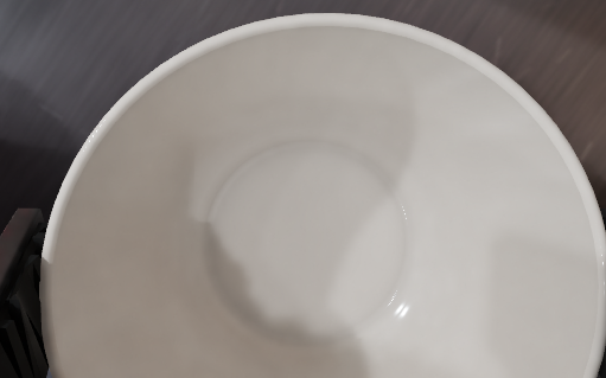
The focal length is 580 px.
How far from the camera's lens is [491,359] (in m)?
0.118

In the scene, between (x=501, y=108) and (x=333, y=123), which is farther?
(x=333, y=123)

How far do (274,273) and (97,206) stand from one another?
0.051 m

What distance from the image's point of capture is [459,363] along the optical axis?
4.87 inches

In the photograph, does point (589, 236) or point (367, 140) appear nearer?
point (589, 236)

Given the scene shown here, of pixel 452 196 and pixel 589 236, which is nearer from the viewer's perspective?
pixel 589 236

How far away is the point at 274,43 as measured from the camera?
9.3cm

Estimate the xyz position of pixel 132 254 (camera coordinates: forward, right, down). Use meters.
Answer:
(0.117, -0.035, 0.013)

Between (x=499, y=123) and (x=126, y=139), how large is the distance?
0.064 meters

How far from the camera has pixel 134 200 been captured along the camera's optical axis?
0.370 feet

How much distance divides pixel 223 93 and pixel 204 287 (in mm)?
50

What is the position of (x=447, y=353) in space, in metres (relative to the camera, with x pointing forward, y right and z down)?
(0.127, 0.031, 0.035)

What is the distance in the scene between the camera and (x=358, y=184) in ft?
0.446

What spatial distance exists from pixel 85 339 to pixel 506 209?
0.269ft

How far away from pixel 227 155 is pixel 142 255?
0.029m

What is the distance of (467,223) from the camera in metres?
0.127

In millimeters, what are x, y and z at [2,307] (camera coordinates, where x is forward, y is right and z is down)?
(80, -43, 17)

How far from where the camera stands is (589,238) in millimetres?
96

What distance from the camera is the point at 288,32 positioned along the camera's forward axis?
0.090m

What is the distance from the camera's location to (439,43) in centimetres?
8.9

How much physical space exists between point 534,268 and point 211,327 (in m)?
0.070
